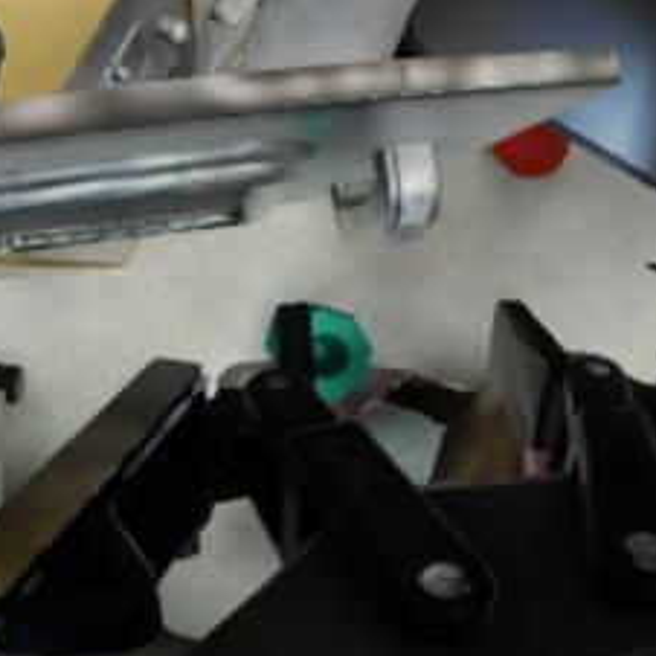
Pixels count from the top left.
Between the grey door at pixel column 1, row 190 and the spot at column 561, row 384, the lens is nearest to the spot at column 561, row 384.
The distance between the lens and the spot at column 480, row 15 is 43 centimeters.
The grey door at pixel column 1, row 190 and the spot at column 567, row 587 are 15 centimeters apart.
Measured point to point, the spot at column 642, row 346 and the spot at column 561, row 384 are 125 centimeters apart.
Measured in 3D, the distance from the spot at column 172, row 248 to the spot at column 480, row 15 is 76 centimeters.
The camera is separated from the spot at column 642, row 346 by 125 centimeters.
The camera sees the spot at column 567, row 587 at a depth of 8 centimeters.
